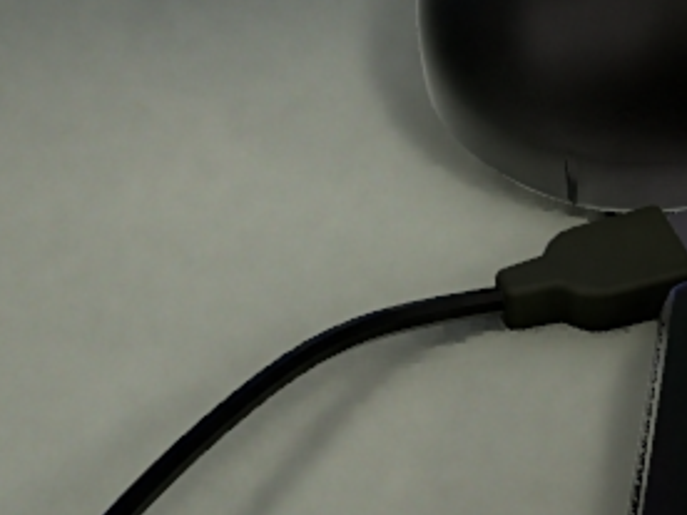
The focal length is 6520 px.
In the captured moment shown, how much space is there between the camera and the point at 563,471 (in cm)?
79.4

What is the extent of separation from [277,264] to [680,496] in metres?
0.08

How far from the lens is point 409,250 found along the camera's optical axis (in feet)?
2.71

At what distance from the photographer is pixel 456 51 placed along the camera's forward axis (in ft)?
2.72

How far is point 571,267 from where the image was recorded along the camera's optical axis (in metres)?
0.81

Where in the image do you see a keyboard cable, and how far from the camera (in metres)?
[591,259], 0.812 metres

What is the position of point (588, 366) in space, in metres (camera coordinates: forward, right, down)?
(0.808, 0.030, 0.014)

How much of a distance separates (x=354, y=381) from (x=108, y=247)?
42 millimetres

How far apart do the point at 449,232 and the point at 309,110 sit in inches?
1.23

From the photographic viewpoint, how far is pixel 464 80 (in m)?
0.83

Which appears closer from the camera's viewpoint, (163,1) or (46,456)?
(46,456)

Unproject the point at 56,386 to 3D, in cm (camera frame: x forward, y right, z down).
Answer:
(81.0, -3.6, 1.6)

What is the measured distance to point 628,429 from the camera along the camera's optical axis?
0.80 meters

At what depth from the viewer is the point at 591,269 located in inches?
31.93

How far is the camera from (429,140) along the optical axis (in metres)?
0.84
